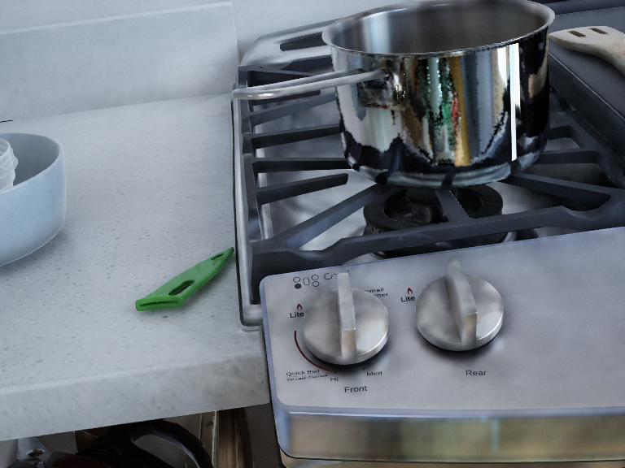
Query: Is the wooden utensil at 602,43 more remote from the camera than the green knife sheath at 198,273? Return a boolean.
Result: true
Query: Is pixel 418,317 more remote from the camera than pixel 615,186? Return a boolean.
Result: false
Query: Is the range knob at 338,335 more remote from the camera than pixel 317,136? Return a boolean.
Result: false
